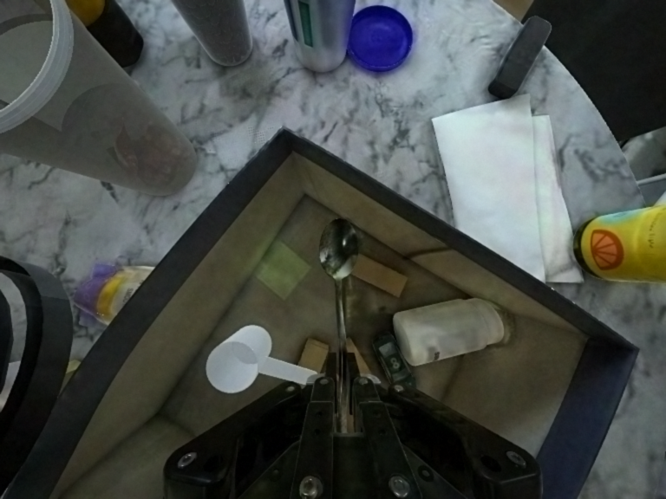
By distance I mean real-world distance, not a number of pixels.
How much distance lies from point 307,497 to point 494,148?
35.3cm

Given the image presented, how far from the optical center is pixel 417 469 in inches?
2.64

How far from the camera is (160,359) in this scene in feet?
0.563

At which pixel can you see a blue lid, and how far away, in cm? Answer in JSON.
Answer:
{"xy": [376, 31], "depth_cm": 25.9}

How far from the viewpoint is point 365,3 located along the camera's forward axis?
0.874 feet

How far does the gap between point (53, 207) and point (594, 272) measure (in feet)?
2.142

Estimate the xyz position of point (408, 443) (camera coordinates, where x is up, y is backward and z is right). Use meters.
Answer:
(-0.097, -0.099, 0.038)

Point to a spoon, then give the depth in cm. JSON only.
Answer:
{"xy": [335, 256], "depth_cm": 16.1}

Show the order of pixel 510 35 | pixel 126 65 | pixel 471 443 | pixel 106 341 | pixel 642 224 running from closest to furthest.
1. pixel 471 443
2. pixel 106 341
3. pixel 642 224
4. pixel 126 65
5. pixel 510 35

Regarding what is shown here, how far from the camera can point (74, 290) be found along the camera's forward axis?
9.05 inches

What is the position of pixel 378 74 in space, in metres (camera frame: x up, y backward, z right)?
(0.231, -0.260, 0.060)

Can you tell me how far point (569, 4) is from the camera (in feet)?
1.423

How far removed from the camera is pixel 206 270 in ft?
0.513

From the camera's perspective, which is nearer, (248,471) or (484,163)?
(248,471)

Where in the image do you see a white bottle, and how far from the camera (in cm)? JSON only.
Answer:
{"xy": [444, 332], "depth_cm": 18.5}

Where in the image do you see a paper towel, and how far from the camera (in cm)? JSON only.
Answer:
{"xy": [561, 234], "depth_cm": 25.1}

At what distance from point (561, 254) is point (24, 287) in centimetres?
38.9

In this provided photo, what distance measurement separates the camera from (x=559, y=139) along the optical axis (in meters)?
0.262

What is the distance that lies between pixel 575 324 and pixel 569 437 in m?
0.074

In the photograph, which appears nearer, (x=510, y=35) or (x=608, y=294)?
(x=608, y=294)

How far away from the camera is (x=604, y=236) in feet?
0.722
